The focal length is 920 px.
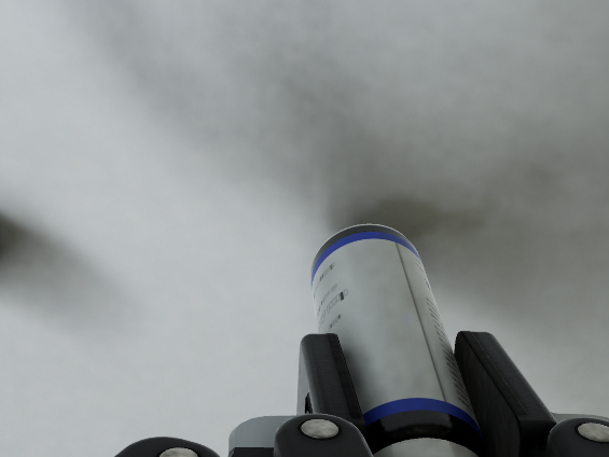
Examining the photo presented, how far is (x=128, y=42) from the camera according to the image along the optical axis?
194 mm

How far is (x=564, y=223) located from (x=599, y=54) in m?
0.042

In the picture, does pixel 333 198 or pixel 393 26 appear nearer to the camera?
pixel 393 26

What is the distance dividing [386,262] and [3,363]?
4.48 inches

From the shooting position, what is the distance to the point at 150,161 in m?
0.209

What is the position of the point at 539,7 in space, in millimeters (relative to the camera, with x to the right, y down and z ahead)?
(49, -46, 196)

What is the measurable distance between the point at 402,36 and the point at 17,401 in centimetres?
13.9

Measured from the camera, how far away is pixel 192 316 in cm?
23.3

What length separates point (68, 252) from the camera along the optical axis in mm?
221

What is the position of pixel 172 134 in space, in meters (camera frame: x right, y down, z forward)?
(-0.030, -0.021, 0.206)

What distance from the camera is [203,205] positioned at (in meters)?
0.216

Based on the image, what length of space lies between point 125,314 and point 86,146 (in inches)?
1.87

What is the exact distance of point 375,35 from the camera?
0.197m

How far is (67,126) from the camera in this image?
0.203m

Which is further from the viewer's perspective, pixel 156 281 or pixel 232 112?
pixel 156 281

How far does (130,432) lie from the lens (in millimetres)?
252

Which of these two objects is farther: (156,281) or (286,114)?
(156,281)

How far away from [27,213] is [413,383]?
10.9cm

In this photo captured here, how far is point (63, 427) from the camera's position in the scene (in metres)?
0.250

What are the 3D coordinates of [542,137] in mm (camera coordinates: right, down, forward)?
(54, -21, 212)
